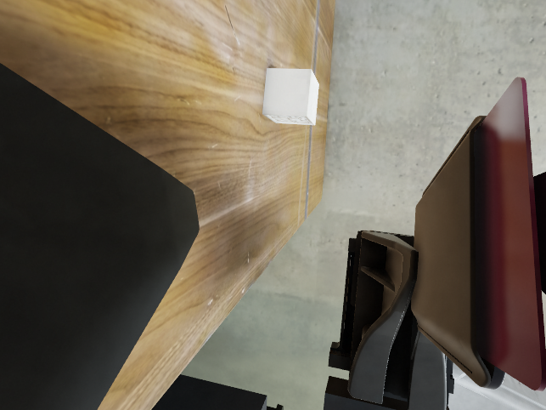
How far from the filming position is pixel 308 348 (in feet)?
3.229

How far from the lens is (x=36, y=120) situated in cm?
3.5

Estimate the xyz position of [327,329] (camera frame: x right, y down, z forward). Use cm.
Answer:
(16.4, 34.6, 95.5)

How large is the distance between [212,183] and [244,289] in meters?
0.156

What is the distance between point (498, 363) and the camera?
6.0 cm

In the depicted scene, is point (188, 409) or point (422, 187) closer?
point (188, 409)

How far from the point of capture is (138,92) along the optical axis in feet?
0.581

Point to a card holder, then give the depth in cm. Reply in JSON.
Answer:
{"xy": [441, 219], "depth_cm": 9.8}

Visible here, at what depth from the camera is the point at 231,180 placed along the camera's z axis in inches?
12.02

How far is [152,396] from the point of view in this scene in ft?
0.774

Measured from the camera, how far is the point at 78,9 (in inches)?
5.37

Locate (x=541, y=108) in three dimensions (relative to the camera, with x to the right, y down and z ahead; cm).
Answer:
(64.0, -22.9, 67.6)

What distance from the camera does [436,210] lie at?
105 millimetres

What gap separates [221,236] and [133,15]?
18.8 centimetres

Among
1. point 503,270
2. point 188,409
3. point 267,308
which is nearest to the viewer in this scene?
point 503,270

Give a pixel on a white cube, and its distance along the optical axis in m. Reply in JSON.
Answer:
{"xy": [295, 91], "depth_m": 0.343}

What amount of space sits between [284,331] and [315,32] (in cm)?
81.2

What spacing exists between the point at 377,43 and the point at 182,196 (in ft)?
2.768

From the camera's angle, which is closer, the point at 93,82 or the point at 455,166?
the point at 455,166
